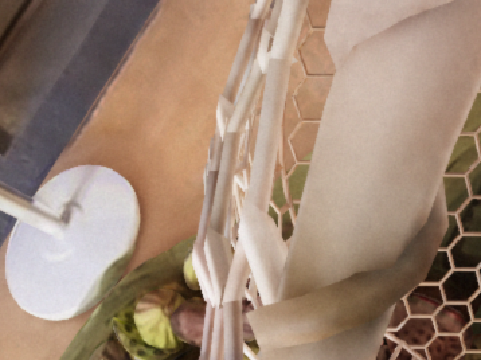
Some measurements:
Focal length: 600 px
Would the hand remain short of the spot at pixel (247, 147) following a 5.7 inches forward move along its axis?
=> Yes.
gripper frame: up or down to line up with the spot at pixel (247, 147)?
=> Down.
